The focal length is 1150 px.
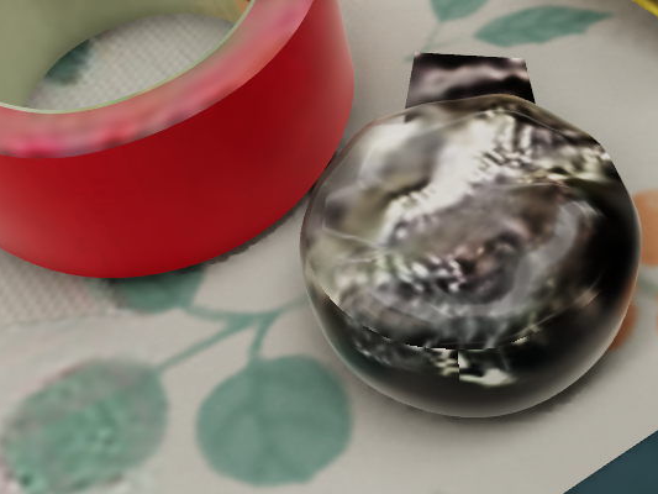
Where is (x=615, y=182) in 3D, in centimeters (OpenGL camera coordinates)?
(5.4, 1.2, -21.9)

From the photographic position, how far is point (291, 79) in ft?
0.781

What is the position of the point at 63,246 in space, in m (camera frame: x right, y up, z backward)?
(-0.058, 0.000, -0.250)

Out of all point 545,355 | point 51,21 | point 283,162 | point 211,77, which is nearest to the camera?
point 545,355

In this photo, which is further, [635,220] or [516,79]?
[516,79]

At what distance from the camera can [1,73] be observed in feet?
0.939

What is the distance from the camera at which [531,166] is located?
0.221m

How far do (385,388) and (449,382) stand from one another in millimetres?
17

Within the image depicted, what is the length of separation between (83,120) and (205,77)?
25 mm

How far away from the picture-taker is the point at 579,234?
20.9 cm

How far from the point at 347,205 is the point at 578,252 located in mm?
46

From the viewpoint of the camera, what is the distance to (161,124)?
223mm

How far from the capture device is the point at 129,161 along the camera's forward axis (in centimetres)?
22.6

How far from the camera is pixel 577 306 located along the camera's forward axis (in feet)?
0.675

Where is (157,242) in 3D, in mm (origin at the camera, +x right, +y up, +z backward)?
(-37, 1, -248)

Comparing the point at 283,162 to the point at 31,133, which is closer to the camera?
the point at 31,133

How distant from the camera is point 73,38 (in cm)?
30.6

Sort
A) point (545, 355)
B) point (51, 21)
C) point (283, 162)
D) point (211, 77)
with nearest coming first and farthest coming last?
point (545, 355) < point (211, 77) < point (283, 162) < point (51, 21)

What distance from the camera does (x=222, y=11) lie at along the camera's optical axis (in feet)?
0.995

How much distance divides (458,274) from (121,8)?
0.142m

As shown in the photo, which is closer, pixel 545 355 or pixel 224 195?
pixel 545 355

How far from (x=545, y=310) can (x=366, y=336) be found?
33 millimetres
